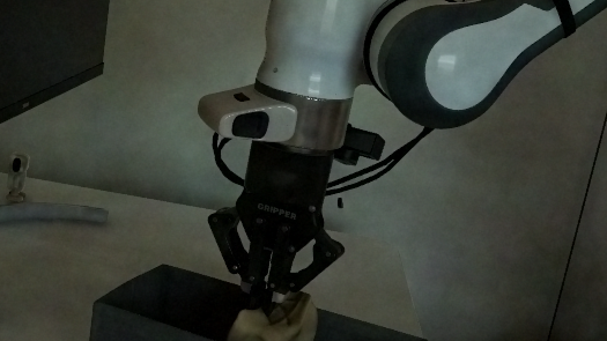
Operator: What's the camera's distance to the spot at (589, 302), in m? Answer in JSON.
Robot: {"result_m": 2.07}
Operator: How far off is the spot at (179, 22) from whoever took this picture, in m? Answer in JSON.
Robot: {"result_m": 1.93}
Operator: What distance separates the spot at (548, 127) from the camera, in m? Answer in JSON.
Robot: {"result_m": 1.99}
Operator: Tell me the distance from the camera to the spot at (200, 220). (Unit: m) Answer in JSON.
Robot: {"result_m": 1.75}
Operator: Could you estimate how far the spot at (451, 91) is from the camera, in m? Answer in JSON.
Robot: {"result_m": 0.91}
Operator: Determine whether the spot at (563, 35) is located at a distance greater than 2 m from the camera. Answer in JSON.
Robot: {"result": false}
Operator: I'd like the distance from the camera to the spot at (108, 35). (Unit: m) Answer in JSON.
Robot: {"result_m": 1.93}
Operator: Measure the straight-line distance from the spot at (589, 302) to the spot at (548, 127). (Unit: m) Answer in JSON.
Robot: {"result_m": 0.34}
